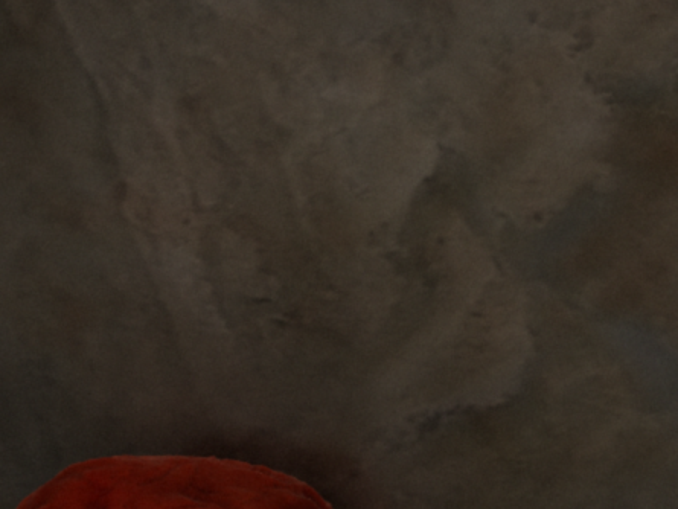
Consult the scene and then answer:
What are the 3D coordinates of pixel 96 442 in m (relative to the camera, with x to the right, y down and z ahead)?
(-0.056, 0.044, 0.166)

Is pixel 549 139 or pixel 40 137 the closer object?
pixel 549 139

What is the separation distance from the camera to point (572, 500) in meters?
0.15

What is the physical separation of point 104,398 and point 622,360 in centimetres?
11.3

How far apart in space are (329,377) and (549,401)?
1.78 inches

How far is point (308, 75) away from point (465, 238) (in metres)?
0.05

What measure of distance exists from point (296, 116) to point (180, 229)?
1.51 inches

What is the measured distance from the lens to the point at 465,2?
0.555 feet

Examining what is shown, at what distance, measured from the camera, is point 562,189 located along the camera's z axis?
0.16 metres

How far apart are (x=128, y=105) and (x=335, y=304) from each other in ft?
0.24

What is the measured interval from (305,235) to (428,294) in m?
0.03

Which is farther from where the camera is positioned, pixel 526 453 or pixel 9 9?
pixel 9 9

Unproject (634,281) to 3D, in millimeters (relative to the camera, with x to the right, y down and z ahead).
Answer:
(60, 5, 153)

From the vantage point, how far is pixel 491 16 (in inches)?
6.60

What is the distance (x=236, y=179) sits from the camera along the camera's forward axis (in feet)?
0.56

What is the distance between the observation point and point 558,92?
0.16 m

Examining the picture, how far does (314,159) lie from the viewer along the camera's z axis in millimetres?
169

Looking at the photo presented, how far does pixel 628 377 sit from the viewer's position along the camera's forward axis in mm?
151

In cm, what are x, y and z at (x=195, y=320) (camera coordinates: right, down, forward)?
(-3.3, 1.5, 16.7)

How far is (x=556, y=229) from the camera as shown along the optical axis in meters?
0.16

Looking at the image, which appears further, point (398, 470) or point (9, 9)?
point (9, 9)
